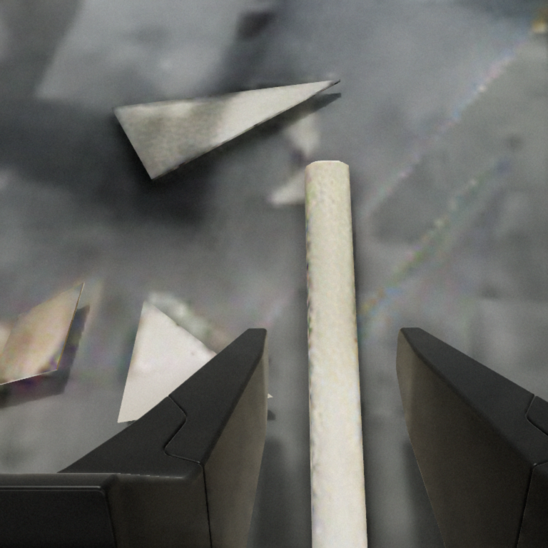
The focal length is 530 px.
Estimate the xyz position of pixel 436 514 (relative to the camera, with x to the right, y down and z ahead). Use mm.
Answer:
(27, 40, 88)

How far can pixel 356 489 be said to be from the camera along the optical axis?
0.107 metres

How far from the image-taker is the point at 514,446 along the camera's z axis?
62 millimetres

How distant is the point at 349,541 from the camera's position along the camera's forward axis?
0.343ft

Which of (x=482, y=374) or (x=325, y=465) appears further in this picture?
(x=325, y=465)

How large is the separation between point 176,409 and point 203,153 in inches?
3.26

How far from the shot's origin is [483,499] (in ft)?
0.231

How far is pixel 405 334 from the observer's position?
102 mm

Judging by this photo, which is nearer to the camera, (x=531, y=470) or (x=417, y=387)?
(x=531, y=470)

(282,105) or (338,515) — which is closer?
(338,515)

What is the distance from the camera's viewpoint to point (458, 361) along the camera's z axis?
0.288ft

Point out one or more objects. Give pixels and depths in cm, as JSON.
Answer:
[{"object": "wooden stick", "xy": [327, 190], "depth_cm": 12.7}]

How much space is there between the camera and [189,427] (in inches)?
2.66

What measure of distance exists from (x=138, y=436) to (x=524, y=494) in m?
0.046

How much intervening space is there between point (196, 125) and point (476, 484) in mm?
108

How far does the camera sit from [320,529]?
106mm

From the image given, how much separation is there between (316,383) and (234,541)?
4.3 cm

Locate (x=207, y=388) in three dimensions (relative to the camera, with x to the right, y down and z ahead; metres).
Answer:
(-0.010, 0.017, 0.079)
